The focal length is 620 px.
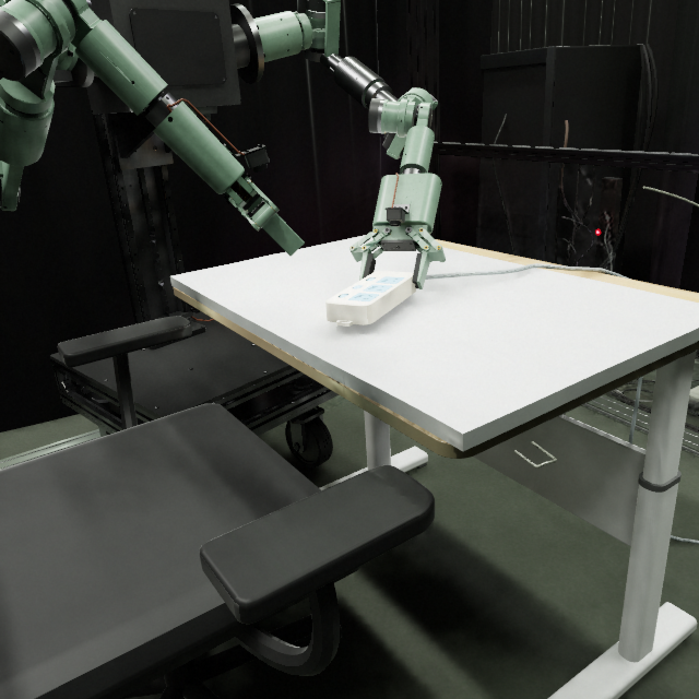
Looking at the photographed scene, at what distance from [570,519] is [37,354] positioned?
164.6 cm

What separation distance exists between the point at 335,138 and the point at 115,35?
5.851ft

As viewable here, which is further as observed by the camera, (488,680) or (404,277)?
(488,680)

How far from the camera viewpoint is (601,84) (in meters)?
2.229

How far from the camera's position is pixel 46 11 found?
0.576 m

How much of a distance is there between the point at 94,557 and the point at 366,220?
1995 mm

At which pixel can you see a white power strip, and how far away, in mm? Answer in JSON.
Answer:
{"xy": [359, 309], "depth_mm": 818}

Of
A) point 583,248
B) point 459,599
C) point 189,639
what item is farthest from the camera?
point 583,248

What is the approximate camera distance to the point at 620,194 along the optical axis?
2366mm

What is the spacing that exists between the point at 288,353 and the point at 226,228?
1445 mm

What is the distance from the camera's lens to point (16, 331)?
194.1 cm

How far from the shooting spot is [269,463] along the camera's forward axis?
3.028ft

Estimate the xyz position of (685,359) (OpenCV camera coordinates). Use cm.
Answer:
(45.2, 1.4, 83.8)

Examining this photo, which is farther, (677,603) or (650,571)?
(677,603)

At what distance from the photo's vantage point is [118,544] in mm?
772

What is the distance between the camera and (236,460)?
937 millimetres

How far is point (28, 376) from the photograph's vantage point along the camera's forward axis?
1997 mm

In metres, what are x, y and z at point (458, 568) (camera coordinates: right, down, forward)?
(0.229, 0.462, 1.315)
